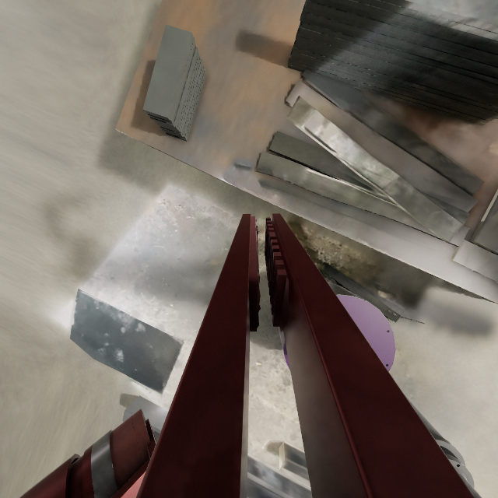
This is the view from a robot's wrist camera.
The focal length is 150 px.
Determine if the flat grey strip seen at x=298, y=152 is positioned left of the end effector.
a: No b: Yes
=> a: No
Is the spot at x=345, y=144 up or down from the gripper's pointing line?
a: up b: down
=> a: up
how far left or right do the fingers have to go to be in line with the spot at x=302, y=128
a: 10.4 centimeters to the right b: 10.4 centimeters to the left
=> a: 10.4 centimeters to the right
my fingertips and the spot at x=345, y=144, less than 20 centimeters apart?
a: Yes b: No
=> b: No
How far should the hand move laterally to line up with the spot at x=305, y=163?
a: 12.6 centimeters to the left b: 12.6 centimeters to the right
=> b: 12.6 centimeters to the right
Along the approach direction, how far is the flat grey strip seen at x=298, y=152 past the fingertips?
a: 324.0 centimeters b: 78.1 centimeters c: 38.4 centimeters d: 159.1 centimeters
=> c: 38.4 centimeters
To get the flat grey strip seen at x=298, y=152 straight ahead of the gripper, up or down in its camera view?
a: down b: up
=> b: up
